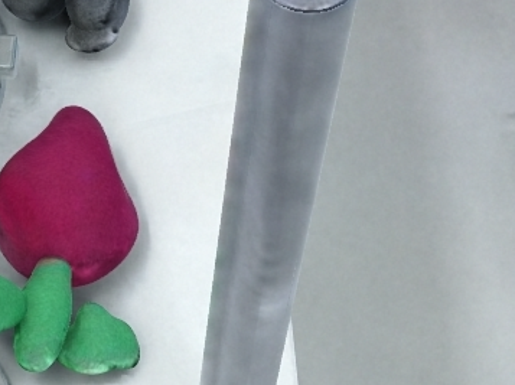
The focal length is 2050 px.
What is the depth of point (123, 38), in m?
0.888
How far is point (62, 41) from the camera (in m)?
0.887
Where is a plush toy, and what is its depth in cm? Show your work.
Position in the image: (78, 232)
Edge pixels: (38, 131), (38, 372)
Size in the image = 372 - 131 = 241 px
True size ≈ 9.7 cm
Distance from the camera = focal length · true size / size in the image = 2050 · 9.7 / 241 = 82.5 cm
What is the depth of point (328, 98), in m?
0.507
